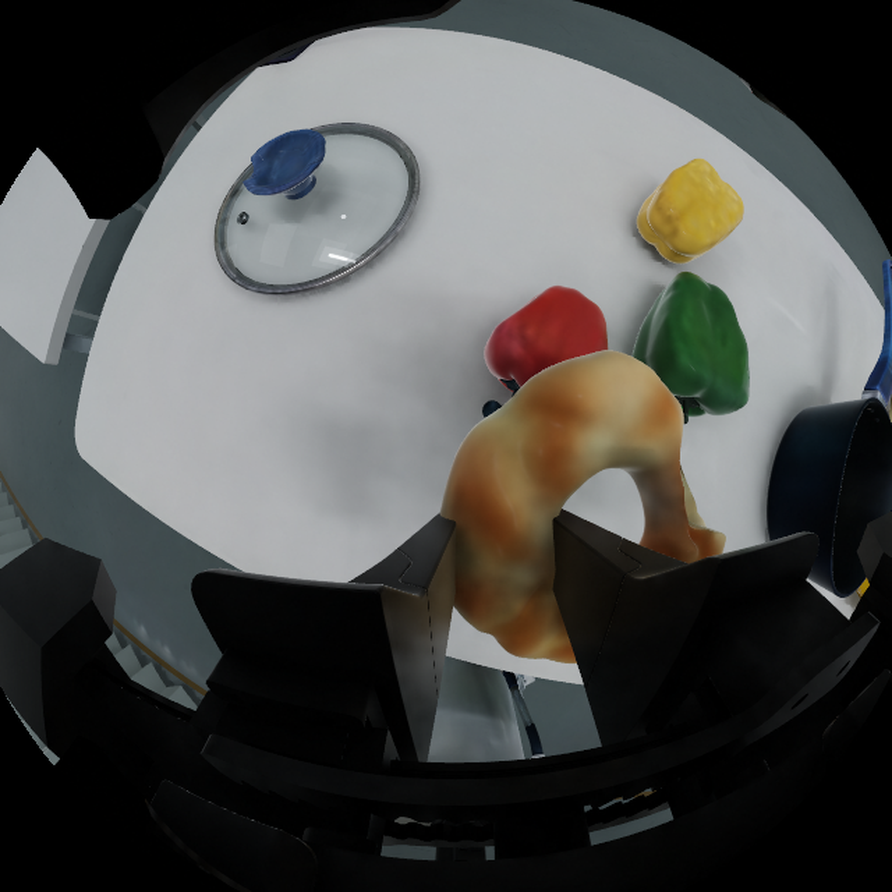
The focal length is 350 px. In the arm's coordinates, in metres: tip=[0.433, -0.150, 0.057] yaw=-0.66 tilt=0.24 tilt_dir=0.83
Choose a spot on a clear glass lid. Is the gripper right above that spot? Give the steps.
Clear glass lid: at (328, 173)
Where the gripper would land: (472, 476)
Gap right in the image ≈ -0.094 m
Gap up in the image ≈ 0.216 m
Image right, in the arm's axes = (cos(yaw), sin(yaw)) = (cos(-0.66), sin(-0.66)) = (0.790, -0.613)
Image up, in the arm's axes = (-sin(yaw), cos(yaw)) = (0.613, 0.790)
Move = gap right × image right + gap up × image up = -0.094 × (0.790, -0.613) + 0.216 × (0.613, 0.790) = (0.058, 0.228) m
Goal = tip + move = (0.433, -0.150) + (0.058, 0.228) = (0.491, 0.078) m
Length of the move = √(0.058² + 0.228²) = 0.235 m
Lined up (within 0.02 m)? 0.235 ≥ 0.02, so no
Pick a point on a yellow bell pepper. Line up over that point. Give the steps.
Yellow bell pepper: at (676, 208)
Where the gripper would land: (472, 476)
Gap right in the image ≈ 0.140 m
Gap up in the image ≈ 0.173 m
Image right, in the arm's axes = (cos(yaw), sin(yaw)) = (cos(-0.66), sin(-0.66)) = (0.790, -0.613)
Image up, in the arm's axes = (-sin(yaw), cos(yaw)) = (0.613, 0.790)
Move = gap right × image right + gap up × image up = 0.140 × (0.790, -0.613) + 0.173 × (0.613, 0.790) = (0.217, 0.051) m
Goal = tip + move = (0.433, -0.150) + (0.217, 0.051) = (0.650, -0.099) m
Length of the move = √(0.217² + 0.051²) = 0.223 m
Already lined up (within 0.02 m)? 0.223 ≥ 0.02, so no
